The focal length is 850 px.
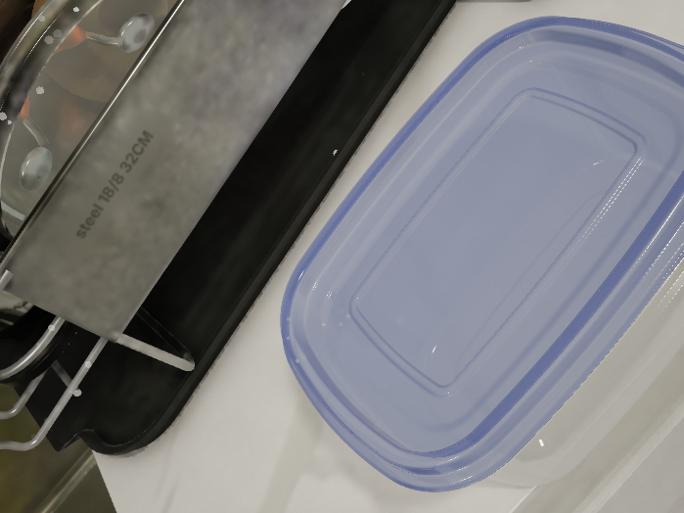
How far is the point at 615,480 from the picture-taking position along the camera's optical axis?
0.346m

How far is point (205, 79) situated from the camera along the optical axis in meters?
0.361

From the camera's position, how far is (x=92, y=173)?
1.137 ft

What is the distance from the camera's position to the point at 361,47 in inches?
18.46

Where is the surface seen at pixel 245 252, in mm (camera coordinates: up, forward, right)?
(2, 451, -51)

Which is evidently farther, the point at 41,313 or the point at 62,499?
the point at 62,499

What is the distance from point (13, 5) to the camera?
0.382 metres

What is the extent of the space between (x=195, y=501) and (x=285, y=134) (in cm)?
20.1

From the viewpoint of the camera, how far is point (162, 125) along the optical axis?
1.170ft

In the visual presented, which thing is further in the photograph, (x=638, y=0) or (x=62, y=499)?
(x=62, y=499)

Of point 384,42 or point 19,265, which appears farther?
point 384,42

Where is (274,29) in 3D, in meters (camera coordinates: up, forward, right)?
(0.098, 0.371, -0.029)

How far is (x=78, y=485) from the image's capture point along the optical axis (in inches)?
33.01

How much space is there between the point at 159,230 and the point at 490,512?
180 mm

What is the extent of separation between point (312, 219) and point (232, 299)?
0.058 metres

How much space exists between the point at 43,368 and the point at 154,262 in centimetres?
9.0

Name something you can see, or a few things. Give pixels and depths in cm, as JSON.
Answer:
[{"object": "blue lunchbox lid", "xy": [433, 267], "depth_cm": 28.4}, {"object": "drying rack", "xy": [242, 160], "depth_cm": 49.0}]

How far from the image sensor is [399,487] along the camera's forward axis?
1.101 feet
